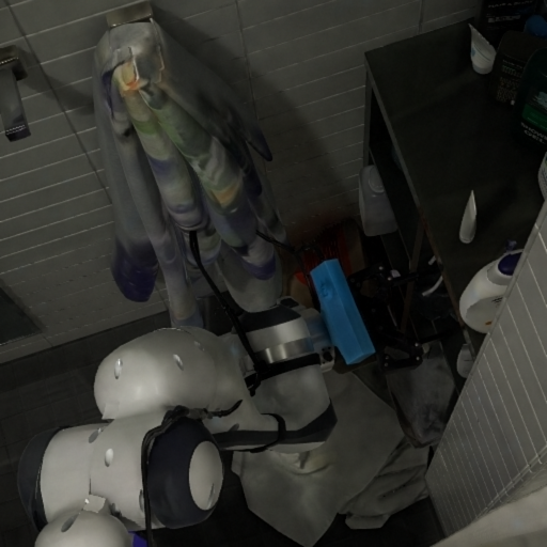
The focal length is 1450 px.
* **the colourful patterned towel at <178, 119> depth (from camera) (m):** 1.58
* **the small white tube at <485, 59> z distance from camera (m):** 1.80
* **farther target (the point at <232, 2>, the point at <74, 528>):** point at <232, 2>
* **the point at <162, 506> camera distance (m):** 1.40
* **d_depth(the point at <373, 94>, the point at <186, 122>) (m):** 0.34
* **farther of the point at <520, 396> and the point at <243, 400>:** point at <243, 400>
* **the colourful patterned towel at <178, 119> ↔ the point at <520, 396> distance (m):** 0.49
